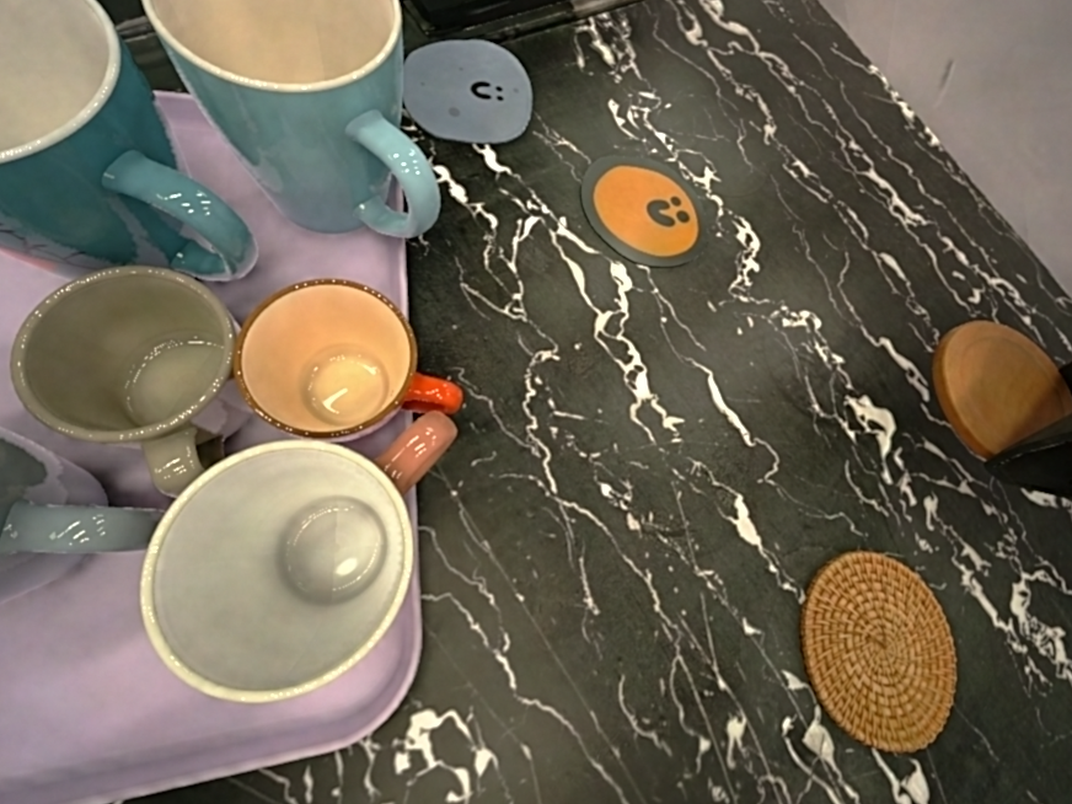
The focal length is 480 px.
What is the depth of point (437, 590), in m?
0.224
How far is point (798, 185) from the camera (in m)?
0.364
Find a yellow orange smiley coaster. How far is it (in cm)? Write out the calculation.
Position in the image: (644, 229)
Edges: (594, 161), (693, 259)
Size in the image = √((693 - 594)² + (259 - 161)²) = 139 px
Actual size ≈ 9.3 cm
Depth = focal length × actual size / size in the image = 480 × 9.3 / 139 = 32.1 cm
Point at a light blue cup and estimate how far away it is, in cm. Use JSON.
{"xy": [282, 103], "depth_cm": 16.3}
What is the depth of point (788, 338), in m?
0.318
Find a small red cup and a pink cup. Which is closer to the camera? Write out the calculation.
Small red cup: pixel (319, 373), depth ≈ 23.0 cm
Pink cup: pixel (285, 614), depth ≈ 18.2 cm
Compare the depths: 18.2 < 23.0
Closer: pink cup
